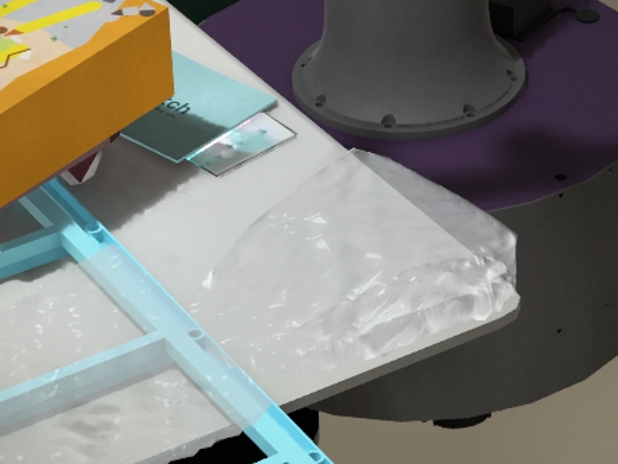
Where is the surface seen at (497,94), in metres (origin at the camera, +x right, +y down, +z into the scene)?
(0.200, -0.146, 2.404)

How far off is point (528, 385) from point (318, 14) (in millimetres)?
519

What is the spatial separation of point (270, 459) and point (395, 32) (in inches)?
45.39

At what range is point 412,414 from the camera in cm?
236.8

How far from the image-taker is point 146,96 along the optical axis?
1488 mm

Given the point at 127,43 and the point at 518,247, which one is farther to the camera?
the point at 518,247

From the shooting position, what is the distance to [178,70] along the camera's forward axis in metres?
1.651

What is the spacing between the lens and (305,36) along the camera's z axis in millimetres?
2563

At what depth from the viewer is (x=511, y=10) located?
2.514m

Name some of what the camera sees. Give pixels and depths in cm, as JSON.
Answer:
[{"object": "clear plastic bag", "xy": [301, 303], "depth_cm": 134.9}, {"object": "small shiny card", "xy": [270, 133], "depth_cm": 157.0}]

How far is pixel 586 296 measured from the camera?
2358 millimetres

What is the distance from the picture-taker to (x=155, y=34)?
1.477 m

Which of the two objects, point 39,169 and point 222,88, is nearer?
point 39,169

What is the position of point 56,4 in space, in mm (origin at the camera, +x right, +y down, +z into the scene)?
(-166, -149, 1491)

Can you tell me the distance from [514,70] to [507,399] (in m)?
0.357

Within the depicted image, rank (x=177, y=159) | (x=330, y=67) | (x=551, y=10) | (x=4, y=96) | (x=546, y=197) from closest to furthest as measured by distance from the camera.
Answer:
(x=4, y=96), (x=177, y=159), (x=546, y=197), (x=330, y=67), (x=551, y=10)

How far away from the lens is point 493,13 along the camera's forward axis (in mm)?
2531

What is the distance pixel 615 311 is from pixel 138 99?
104.3 centimetres
